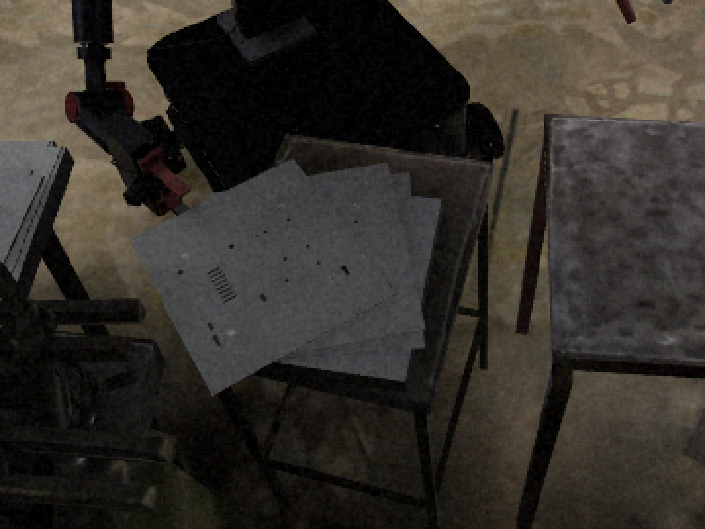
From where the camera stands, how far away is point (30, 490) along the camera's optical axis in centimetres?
70.0

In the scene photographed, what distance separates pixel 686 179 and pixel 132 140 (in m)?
0.774

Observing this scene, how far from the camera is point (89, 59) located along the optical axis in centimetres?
133.2

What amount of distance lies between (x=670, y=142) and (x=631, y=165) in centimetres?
7.5

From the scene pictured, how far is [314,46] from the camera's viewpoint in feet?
6.116

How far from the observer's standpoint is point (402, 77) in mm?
1778

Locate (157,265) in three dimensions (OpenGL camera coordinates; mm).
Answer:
(-263, -1, -1143)

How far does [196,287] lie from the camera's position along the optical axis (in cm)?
111.6

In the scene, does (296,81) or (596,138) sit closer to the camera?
(596,138)

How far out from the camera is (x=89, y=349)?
0.767m

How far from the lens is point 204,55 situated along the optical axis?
1882mm

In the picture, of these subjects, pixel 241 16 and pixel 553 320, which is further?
pixel 241 16

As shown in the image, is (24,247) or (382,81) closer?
(24,247)

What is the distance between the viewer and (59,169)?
103.9 centimetres

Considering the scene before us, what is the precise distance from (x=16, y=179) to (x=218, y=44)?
38.18 inches

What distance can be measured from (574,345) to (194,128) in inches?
39.87

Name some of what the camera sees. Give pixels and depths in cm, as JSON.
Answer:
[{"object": "grey metal plate", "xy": [312, 273], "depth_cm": 110.9}]

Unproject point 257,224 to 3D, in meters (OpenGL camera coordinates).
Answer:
(-0.131, 0.056, -1.166)
